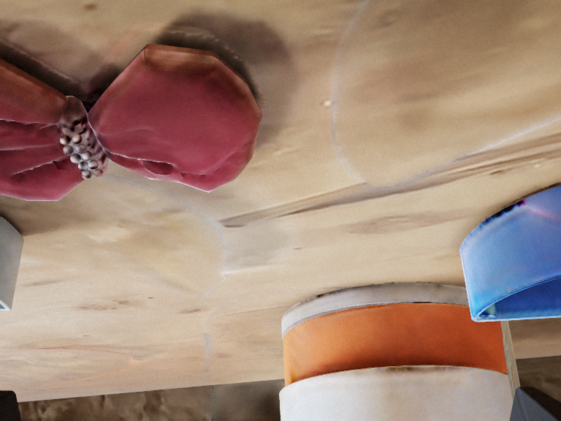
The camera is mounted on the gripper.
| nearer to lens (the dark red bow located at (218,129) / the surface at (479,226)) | dark red bow located at (218,129) |
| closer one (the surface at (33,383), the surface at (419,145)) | surface at (419,145) |
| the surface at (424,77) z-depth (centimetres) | 12.9 |
